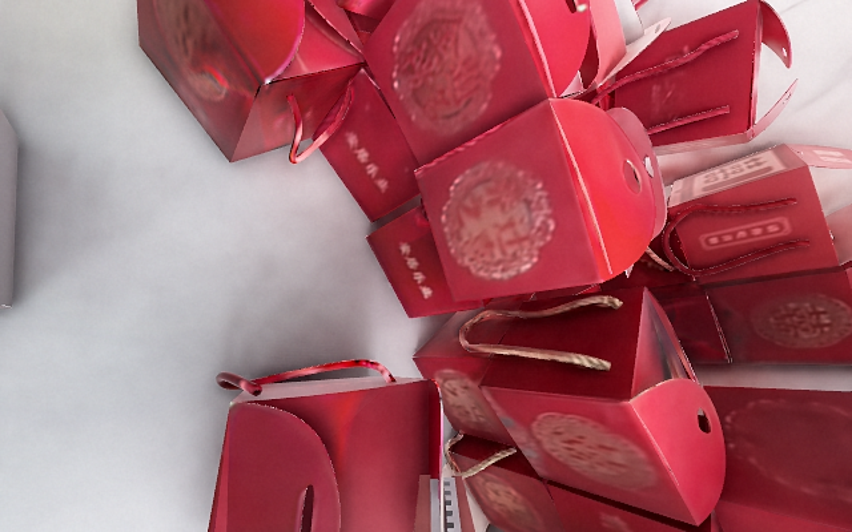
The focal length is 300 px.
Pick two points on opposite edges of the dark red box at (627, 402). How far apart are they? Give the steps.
True size ≈ 12.6 cm
Endpoints: (532, 466), (689, 362)
Size in pixels = √((689 − 532)² + (466 − 362)²) = 188 px
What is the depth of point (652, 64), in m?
0.256
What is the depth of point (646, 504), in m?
0.168
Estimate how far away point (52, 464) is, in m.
0.141
